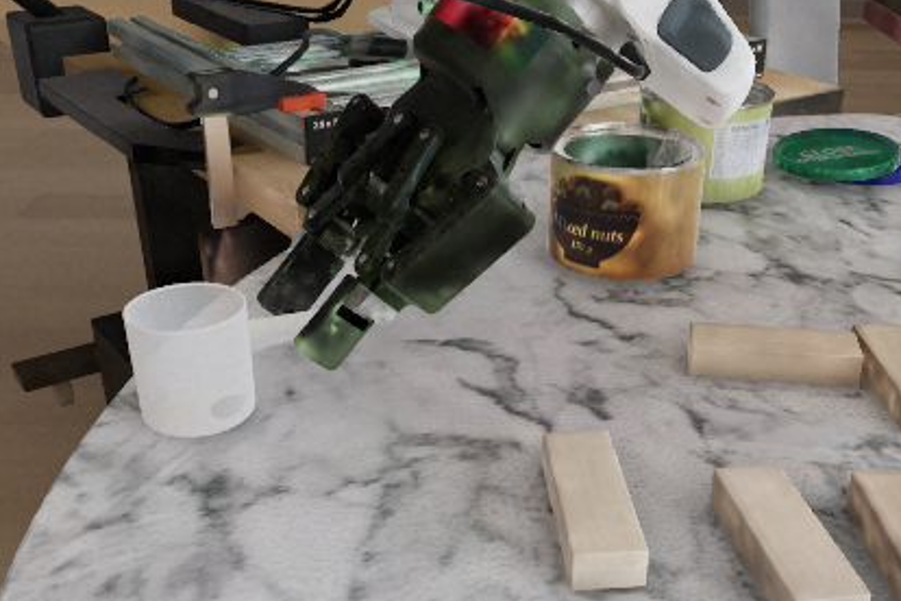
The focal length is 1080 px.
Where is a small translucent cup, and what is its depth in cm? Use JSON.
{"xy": [207, 332], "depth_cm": 41.1}
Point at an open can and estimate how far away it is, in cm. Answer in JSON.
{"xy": [603, 201], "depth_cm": 55.5}
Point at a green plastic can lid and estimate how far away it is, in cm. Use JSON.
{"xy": [845, 151], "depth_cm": 75.1}
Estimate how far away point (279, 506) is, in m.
0.395
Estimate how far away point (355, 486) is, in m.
0.407
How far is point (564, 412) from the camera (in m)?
0.458
